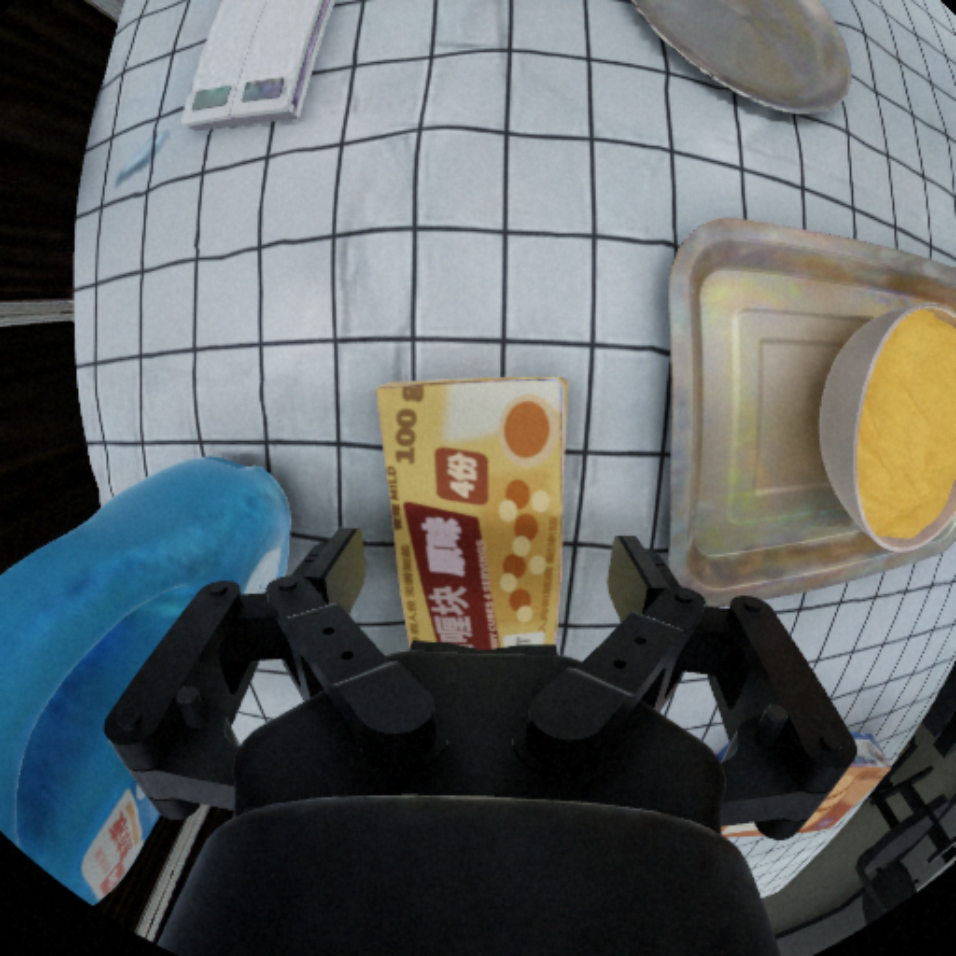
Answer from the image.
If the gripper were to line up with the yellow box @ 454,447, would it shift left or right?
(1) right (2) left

(2)

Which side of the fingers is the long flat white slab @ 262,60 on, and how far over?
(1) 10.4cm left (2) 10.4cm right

(1)

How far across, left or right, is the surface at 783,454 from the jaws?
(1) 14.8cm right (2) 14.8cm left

(1)

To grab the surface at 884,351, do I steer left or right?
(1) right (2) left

(1)

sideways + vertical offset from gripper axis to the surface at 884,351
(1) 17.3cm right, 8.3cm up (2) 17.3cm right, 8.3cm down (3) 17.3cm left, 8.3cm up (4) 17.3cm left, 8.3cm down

(1)

